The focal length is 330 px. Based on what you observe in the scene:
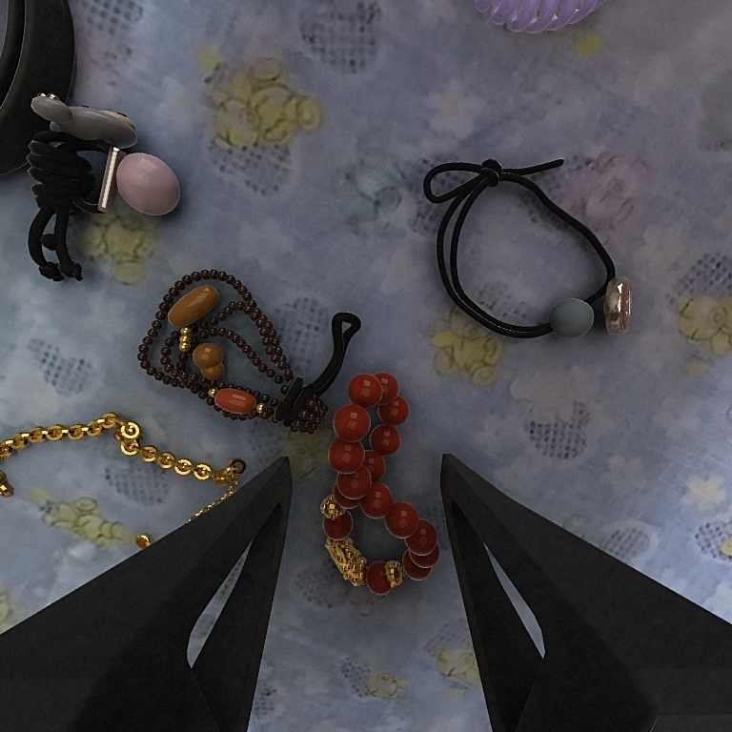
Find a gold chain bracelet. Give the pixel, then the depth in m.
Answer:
(201, 470), 0.118 m

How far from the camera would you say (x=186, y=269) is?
107mm

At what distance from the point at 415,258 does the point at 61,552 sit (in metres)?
0.171

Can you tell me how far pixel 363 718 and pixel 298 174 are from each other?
216mm

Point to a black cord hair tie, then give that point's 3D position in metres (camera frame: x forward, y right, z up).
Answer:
(618, 292), at (0.096, 0.074, 0.022)

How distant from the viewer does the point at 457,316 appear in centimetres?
11.1

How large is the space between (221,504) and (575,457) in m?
0.118

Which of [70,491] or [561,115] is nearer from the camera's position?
[561,115]

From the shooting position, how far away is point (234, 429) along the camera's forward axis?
11.7 cm

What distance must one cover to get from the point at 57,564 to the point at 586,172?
9.18 inches

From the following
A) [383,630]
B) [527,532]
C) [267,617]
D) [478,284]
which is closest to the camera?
[527,532]

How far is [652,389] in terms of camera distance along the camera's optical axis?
11.6 cm

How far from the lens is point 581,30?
0.096 m

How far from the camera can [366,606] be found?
5.18 inches

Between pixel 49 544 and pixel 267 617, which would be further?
pixel 49 544

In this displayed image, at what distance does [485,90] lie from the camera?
98 millimetres

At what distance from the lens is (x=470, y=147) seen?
101mm

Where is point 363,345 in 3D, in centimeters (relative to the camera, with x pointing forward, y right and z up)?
(11.2, -0.1, 0.7)

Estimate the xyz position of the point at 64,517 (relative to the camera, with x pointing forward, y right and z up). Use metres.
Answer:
(0.123, -0.113, -0.056)

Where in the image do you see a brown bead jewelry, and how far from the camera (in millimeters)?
[299, 415], 102 millimeters

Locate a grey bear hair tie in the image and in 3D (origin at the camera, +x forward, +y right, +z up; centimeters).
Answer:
[161,194], at (9.2, -5.7, 4.8)

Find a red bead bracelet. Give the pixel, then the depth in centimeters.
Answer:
[348, 453], 9.1 centimeters
